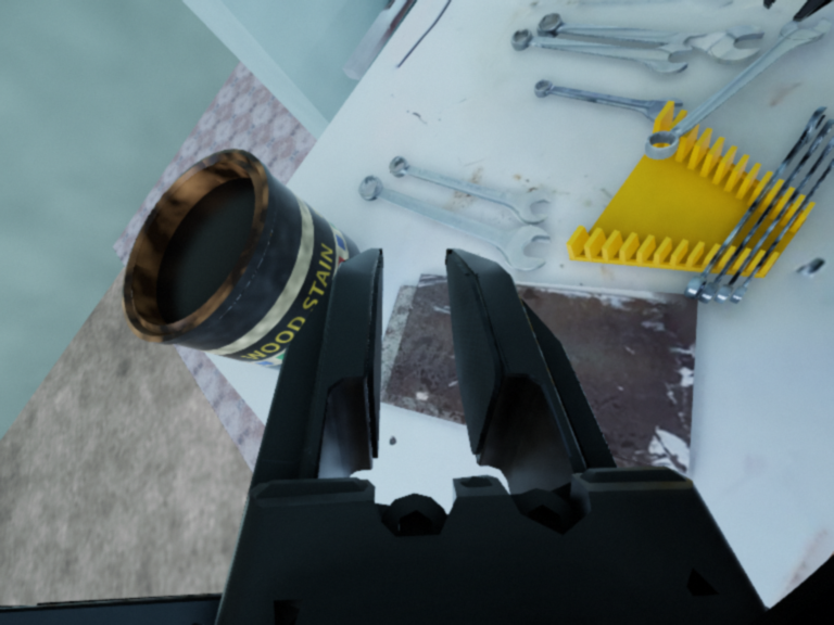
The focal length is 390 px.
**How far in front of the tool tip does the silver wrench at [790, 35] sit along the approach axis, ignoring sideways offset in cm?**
20.0 centimeters.

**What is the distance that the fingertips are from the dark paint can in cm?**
18.3 centimeters.

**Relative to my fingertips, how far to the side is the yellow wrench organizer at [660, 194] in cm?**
17.1 centimeters to the right.

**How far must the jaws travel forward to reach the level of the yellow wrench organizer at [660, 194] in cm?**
14.7 centimeters.

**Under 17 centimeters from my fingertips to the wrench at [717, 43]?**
No.

